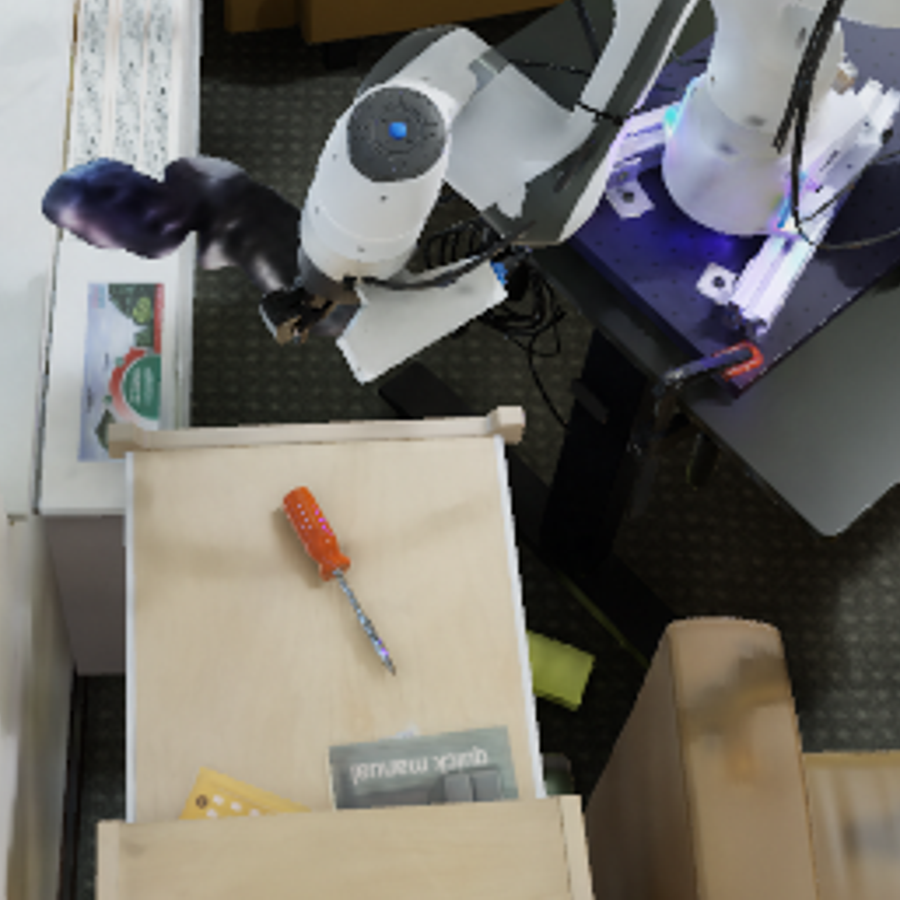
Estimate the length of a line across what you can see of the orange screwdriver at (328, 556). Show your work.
Physical span ~ 18.9 cm
Edge pixels: (292, 490), (393, 675)
Span in pixels = sqrt((393 - 292)**2 + (675 - 490)**2) = 211 px
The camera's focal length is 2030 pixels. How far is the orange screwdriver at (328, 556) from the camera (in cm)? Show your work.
Distance from the camera = focal length * physical span / span in pixels = 2030 * 18.9 / 211 = 181.8 cm
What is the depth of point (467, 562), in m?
1.82
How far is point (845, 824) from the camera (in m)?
1.96
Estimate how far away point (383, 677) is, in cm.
175.8
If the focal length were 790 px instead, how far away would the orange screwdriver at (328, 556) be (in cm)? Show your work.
Distance from the camera = focal length * physical span / span in pixels = 790 * 18.9 / 211 = 70.8 cm
